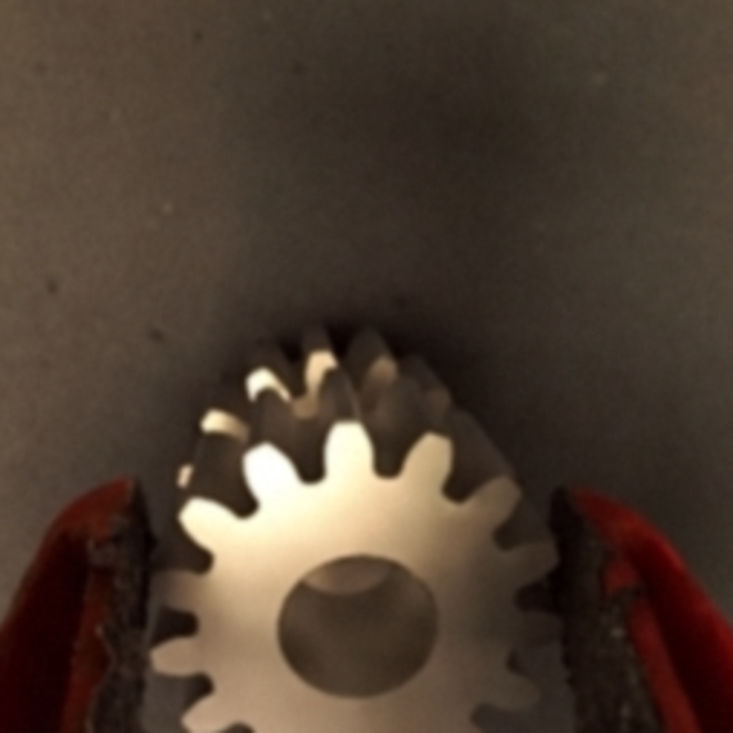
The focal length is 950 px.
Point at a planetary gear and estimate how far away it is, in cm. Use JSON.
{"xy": [238, 520], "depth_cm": 8.8}
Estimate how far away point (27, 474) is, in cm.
15.2
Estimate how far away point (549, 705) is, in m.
0.160
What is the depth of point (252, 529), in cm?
8.9
